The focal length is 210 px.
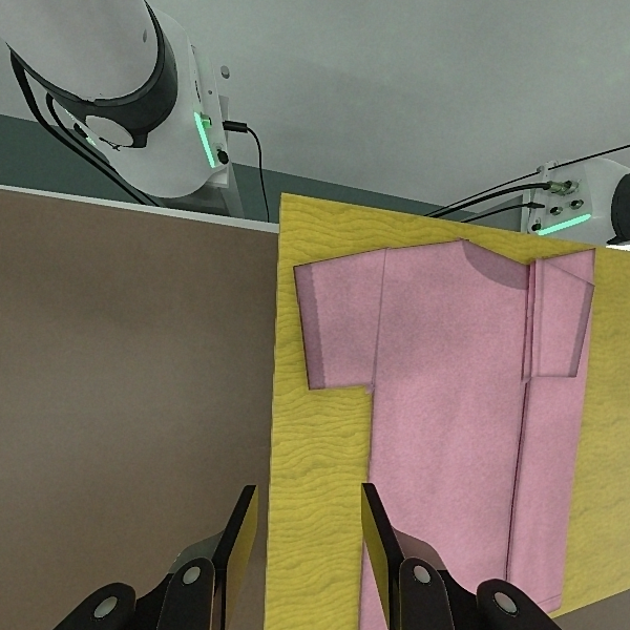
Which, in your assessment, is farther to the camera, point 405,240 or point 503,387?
point 503,387

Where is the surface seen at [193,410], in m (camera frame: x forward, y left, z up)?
(0.245, 0.144, -0.113)

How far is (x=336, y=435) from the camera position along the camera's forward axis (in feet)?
0.575

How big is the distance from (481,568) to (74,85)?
0.579 meters

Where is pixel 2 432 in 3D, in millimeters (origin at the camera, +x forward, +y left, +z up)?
(204, 314, -117)

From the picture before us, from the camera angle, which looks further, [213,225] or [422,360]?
[213,225]

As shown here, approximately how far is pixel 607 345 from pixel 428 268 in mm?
263

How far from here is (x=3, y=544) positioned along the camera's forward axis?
20.6 centimetres

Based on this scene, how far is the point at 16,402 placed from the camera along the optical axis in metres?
0.206

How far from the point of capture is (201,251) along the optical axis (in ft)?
0.795

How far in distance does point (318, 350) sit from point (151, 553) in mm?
327

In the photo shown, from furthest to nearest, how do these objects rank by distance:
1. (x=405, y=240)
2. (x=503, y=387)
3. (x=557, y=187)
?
(x=557, y=187)
(x=503, y=387)
(x=405, y=240)

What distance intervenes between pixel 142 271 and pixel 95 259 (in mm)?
44

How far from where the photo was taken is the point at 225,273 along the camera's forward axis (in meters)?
0.249

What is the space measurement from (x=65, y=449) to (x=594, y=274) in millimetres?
608

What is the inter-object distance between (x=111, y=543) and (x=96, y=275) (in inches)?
11.76

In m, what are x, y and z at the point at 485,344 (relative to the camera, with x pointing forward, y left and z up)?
(0.204, -0.162, -0.029)

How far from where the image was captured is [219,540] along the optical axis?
72mm

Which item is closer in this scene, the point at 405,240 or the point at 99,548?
the point at 405,240

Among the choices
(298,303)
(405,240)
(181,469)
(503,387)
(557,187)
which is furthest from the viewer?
(557,187)

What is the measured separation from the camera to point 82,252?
0.216 m

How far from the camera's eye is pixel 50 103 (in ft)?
0.946

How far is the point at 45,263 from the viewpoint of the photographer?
0.209 m
